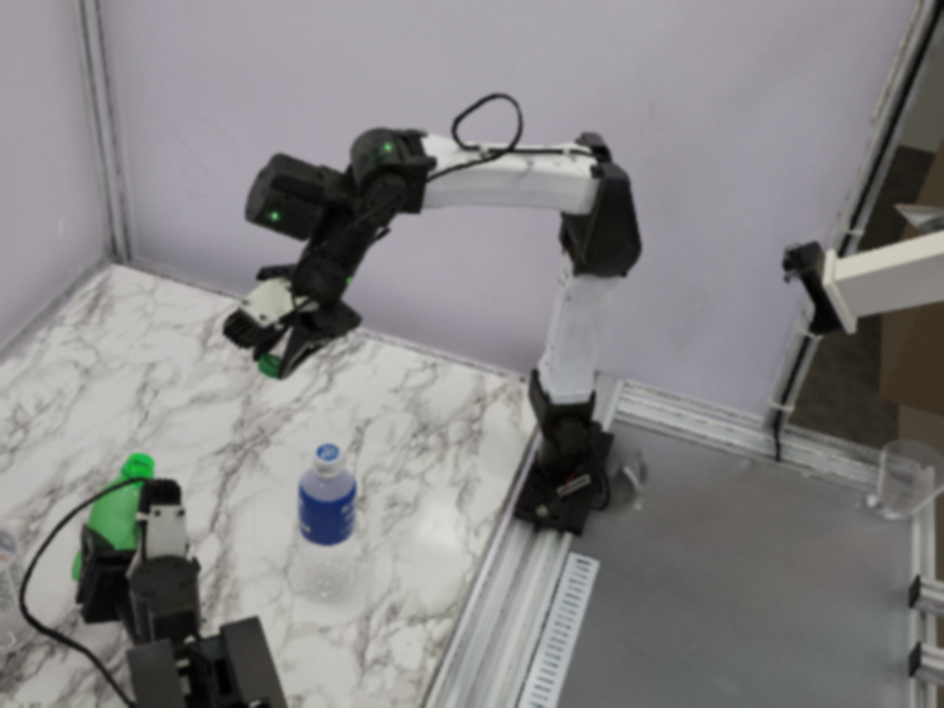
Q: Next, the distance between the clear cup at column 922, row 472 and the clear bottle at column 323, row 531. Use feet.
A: About 2.6 feet.
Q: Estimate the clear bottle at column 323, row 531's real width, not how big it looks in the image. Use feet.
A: About 0.2 feet.
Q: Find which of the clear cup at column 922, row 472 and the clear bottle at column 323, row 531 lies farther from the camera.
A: The clear cup.
